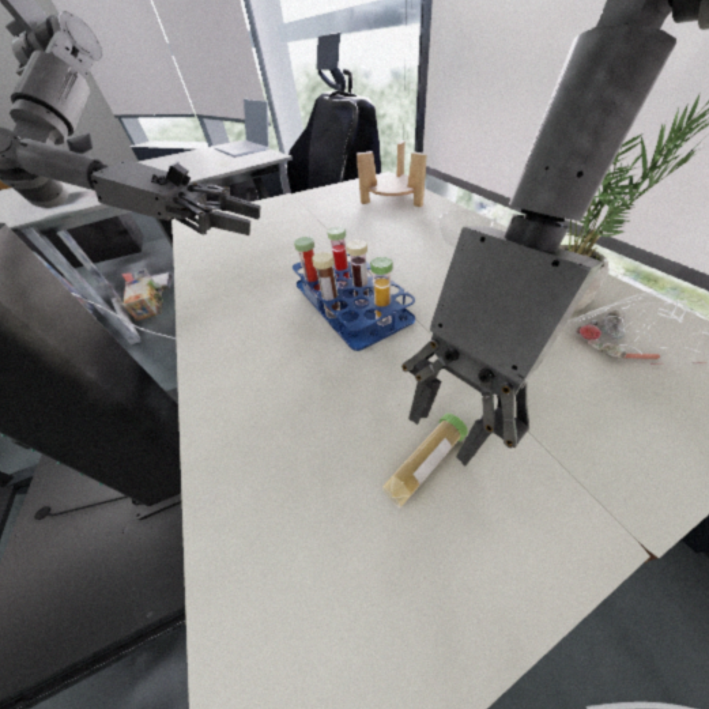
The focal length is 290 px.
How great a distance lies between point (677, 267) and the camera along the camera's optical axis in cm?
60.5

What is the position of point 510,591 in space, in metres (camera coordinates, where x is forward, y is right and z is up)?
(0.262, 0.142, -0.209)

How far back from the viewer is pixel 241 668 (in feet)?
0.839

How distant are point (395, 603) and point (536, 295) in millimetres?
285

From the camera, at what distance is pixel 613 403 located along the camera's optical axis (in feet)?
1.202

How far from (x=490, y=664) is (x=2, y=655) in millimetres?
841

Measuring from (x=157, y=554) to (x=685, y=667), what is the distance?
1.283 m

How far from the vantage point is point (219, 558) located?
309mm

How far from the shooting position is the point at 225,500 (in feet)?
1.133

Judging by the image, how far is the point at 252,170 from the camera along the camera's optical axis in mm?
1552

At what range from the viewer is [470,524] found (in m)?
0.299

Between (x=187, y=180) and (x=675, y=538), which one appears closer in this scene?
(x=675, y=538)

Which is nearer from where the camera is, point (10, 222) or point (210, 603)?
point (210, 603)

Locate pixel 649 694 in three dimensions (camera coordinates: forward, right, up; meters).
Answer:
(0.697, 0.714, -0.808)

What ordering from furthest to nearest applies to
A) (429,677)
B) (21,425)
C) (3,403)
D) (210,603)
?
(21,425), (3,403), (210,603), (429,677)

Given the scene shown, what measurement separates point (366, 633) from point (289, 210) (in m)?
0.985

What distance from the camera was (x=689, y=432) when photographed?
331 millimetres

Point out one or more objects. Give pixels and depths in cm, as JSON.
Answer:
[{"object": "blue rack", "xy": [350, 317], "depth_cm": 53.0}, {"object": "yellow test tube", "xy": [415, 472], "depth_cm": 31.2}, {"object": "wooden stand", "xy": [395, 181], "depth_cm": 88.0}, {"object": "green plant", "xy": [608, 225], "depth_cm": 37.7}]
